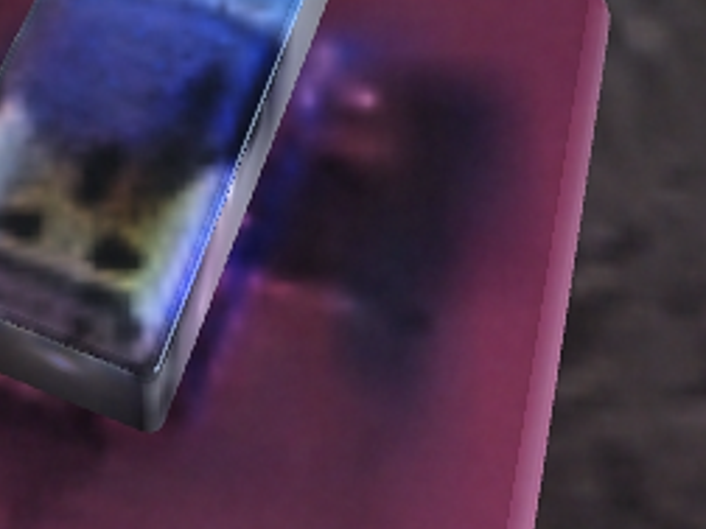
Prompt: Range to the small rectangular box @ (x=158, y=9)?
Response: Estimated at 53.9 centimetres.

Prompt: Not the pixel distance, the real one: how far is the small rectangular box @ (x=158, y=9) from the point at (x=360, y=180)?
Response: It's about 5.2 centimetres.

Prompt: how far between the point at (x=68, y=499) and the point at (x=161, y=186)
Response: Roughly 6.1 centimetres.

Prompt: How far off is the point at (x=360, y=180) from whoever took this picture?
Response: Somewhere near 54.9 centimetres.

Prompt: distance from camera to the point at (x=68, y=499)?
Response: Around 51.1 centimetres.

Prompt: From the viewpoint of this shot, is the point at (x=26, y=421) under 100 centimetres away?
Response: Yes

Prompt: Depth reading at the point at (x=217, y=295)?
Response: Its depth is about 53.5 centimetres.

